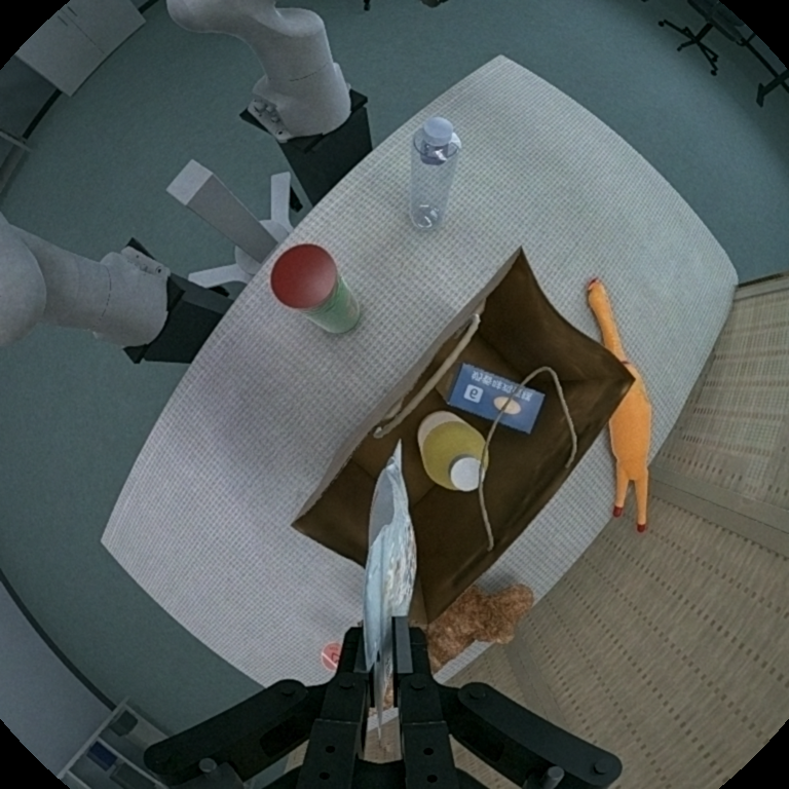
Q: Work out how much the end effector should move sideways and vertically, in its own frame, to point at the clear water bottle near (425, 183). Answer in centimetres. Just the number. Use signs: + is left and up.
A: -4, 35
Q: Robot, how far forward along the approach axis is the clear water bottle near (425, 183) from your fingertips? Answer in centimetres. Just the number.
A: 26
